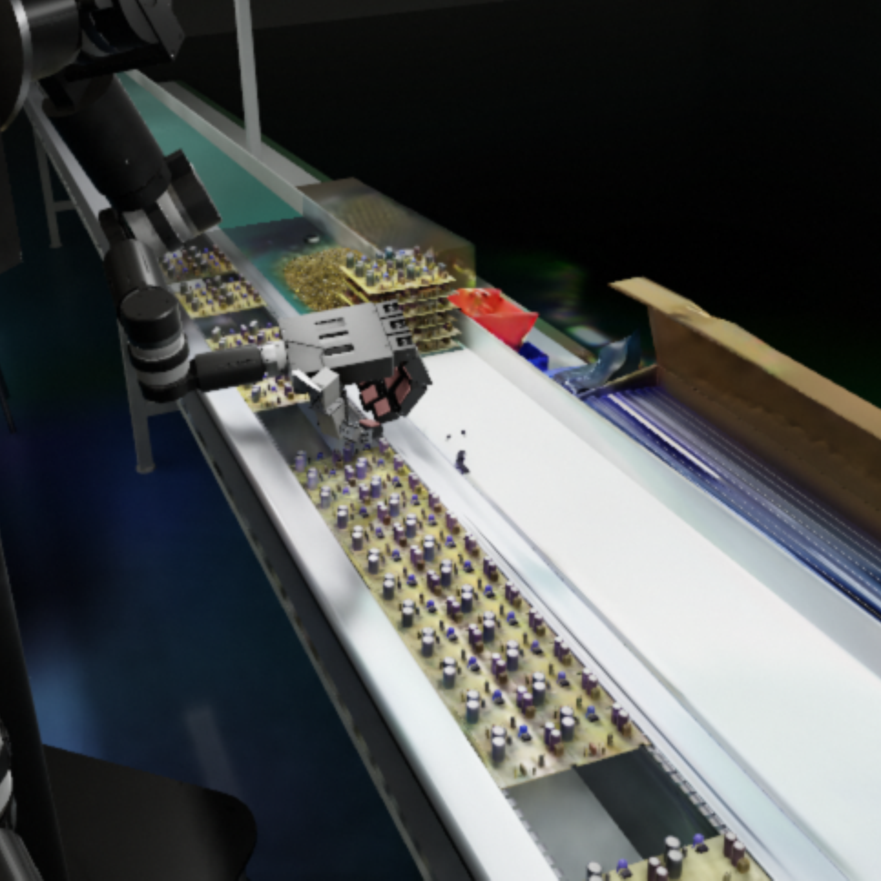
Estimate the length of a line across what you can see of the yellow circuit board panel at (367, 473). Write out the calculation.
Physical size ≈ 13.3 cm
Edges: (304, 488), (404, 465)
Size in pixels = sqrt((404 - 304)^2 + (488 - 465)^2) = 103 px
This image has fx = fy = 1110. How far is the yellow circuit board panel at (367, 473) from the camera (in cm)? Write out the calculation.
Distance from the camera = focal length * physical size / size in pixels = 1110 * 13.3 / 103 = 143.3 cm
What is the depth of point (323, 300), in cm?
200.3
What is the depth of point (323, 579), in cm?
123.4
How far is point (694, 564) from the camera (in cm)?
120.6
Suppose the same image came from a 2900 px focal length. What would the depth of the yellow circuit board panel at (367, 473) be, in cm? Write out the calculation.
Distance from the camera = focal length * physical size / size in pixels = 2900 * 13.3 / 103 = 374.5 cm
